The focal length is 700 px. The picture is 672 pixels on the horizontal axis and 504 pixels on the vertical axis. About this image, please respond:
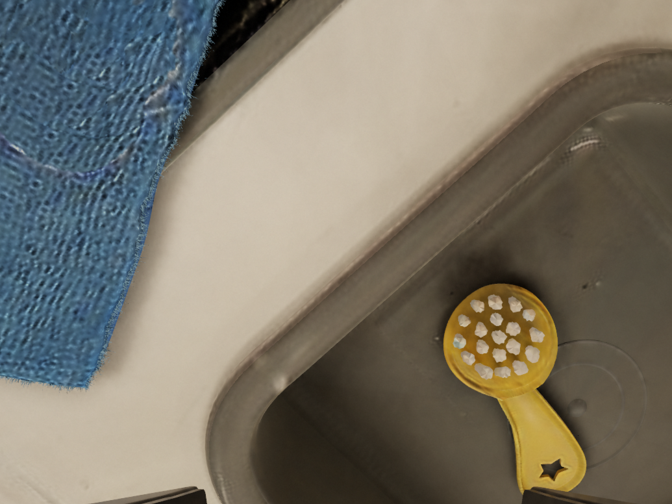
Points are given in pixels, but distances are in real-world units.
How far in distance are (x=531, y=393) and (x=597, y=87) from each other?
131 mm

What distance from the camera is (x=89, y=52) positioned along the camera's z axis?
158 mm

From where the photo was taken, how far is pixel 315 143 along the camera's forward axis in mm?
177

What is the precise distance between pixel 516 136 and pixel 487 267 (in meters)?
0.089

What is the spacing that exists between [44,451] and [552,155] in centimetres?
18.9

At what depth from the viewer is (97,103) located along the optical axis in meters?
0.160

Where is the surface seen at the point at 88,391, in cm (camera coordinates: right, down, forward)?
(-6.6, 3.8, 18.9)

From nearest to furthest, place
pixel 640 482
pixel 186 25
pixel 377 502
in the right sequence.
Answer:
pixel 186 25 < pixel 377 502 < pixel 640 482

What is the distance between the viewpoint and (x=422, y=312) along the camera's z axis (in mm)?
259

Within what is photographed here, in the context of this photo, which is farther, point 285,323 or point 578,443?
point 578,443

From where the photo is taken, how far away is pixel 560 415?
0.899 feet

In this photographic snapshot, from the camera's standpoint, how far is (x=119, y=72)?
6.26 inches

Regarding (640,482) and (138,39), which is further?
(640,482)

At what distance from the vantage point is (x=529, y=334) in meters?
0.252

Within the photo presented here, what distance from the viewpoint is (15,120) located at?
160 mm

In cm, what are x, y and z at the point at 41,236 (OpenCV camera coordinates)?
(-6.9, -0.4, 16.7)

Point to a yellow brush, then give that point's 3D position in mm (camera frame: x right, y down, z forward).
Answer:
(497, 360), at (56, 38, 240)

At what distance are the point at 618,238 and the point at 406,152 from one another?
0.392 ft
